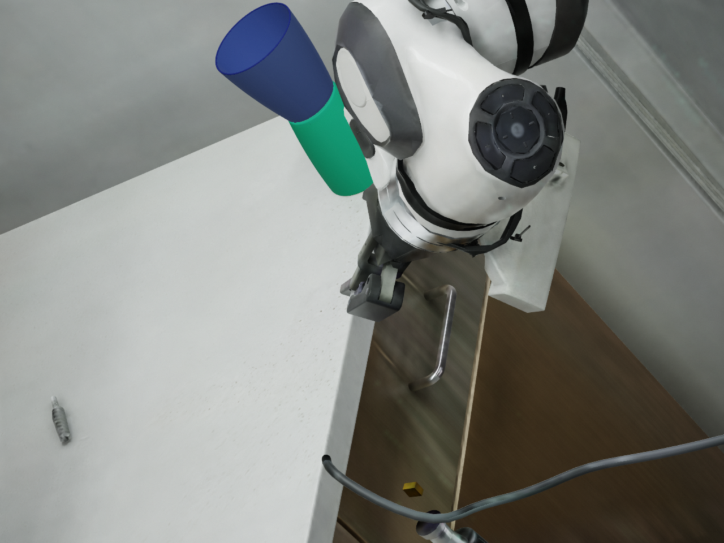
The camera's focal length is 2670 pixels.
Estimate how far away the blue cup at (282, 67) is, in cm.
226.9
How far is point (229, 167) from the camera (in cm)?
241.7
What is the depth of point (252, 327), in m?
2.23
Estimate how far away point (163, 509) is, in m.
2.15
